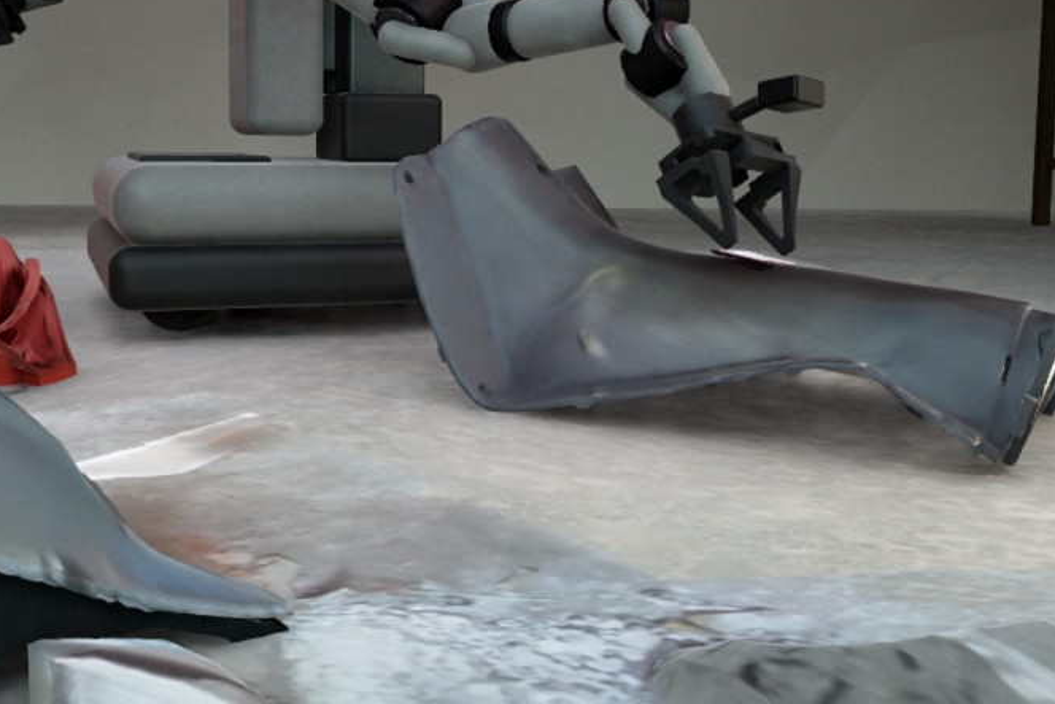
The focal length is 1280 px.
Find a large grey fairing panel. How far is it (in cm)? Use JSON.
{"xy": [515, 324], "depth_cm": 110.3}
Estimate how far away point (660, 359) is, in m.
1.006
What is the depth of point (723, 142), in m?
1.112
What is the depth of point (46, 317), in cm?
118.1
